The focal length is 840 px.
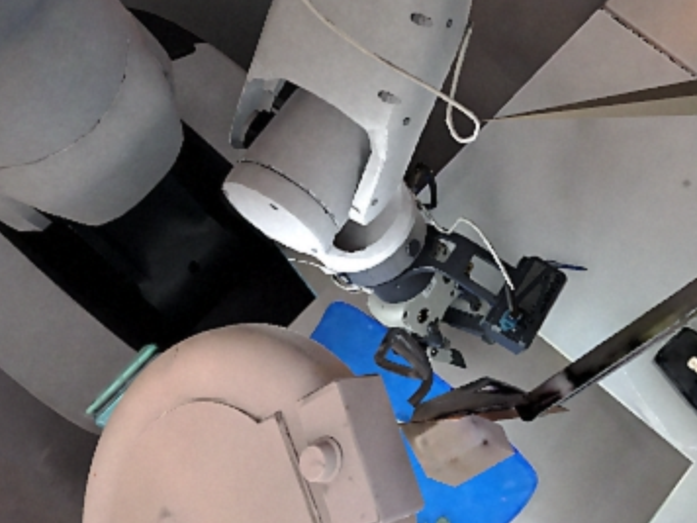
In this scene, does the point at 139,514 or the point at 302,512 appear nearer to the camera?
the point at 302,512

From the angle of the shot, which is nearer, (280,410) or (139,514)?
(280,410)

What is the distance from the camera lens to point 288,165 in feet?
1.729

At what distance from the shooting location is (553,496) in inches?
28.49

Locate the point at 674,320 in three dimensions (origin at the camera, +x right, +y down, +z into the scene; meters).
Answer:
(0.142, 0.026, 0.349)

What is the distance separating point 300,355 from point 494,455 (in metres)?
0.114

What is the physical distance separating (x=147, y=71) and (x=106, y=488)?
1.516ft

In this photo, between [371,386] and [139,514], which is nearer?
[371,386]

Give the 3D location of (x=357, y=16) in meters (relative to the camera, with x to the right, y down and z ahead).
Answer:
(0.007, -0.134, 0.470)

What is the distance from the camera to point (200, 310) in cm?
151.0

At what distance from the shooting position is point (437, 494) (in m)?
0.736

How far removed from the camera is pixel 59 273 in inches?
54.75

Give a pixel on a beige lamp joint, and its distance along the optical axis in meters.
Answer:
[445,439], 0.388 meters

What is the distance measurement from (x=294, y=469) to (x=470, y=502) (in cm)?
35.8

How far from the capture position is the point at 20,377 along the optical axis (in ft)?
4.486

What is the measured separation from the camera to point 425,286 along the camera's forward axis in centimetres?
63.6

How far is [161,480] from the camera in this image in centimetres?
47.2

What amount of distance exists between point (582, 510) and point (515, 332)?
0.230 meters
